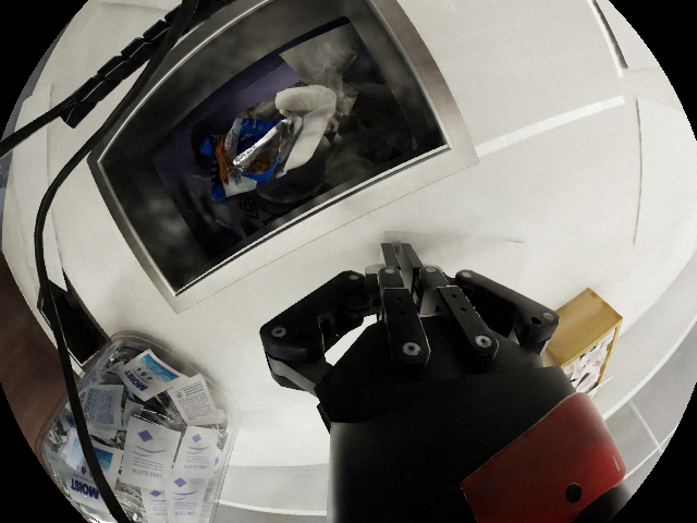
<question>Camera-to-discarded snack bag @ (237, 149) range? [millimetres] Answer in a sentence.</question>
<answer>It's about 289 mm away.</answer>
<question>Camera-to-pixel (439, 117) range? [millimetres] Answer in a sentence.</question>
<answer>It's about 136 mm away.</answer>
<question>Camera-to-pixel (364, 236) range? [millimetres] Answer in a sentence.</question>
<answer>It's about 173 mm away.</answer>
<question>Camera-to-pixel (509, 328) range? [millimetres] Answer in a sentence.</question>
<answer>It's about 108 mm away.</answer>
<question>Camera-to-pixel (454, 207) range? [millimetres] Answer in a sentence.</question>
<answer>It's about 163 mm away.</answer>
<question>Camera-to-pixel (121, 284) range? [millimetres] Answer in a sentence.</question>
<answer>It's about 195 mm away.</answer>
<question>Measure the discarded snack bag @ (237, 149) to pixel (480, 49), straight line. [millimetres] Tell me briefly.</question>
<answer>~293 mm</answer>
